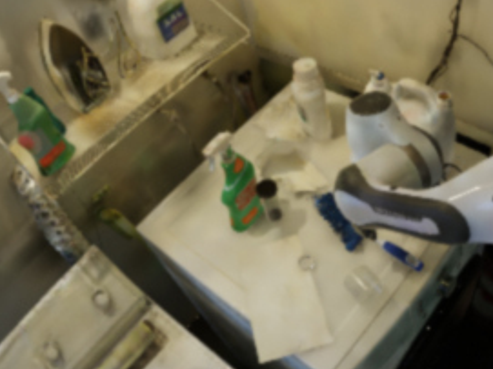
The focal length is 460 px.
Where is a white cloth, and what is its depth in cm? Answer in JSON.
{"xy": [270, 277], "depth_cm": 101.4}
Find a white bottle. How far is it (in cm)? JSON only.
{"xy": [315, 131], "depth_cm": 119.8}
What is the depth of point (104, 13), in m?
1.147
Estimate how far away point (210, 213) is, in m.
1.166
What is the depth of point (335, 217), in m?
1.034
